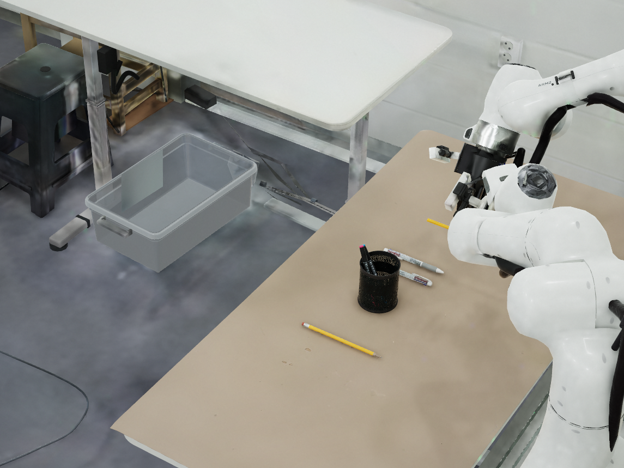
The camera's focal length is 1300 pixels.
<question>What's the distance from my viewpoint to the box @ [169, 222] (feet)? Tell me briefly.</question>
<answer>Its depth is about 14.2 feet.</answer>
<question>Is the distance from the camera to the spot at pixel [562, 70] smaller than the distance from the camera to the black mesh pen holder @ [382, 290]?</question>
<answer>No.</answer>
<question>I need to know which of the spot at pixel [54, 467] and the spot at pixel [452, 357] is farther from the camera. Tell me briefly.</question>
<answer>The spot at pixel [54, 467] is deeper.</answer>
